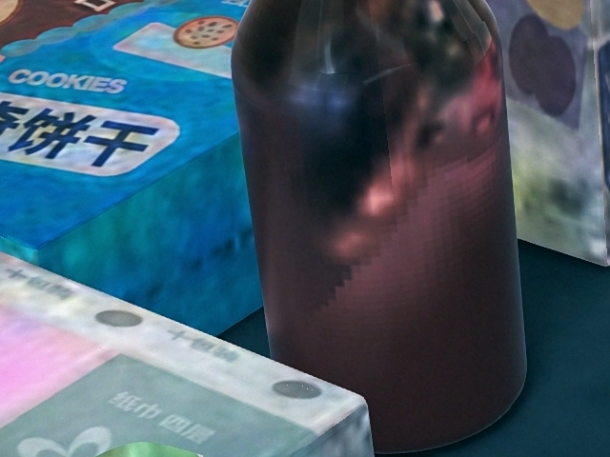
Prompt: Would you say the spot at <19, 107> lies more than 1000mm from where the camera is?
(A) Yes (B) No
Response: (B) No

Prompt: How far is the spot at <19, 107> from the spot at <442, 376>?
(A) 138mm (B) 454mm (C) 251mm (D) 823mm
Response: (A) 138mm

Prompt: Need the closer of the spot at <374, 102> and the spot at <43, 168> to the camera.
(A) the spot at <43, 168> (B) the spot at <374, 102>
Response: (B) the spot at <374, 102>

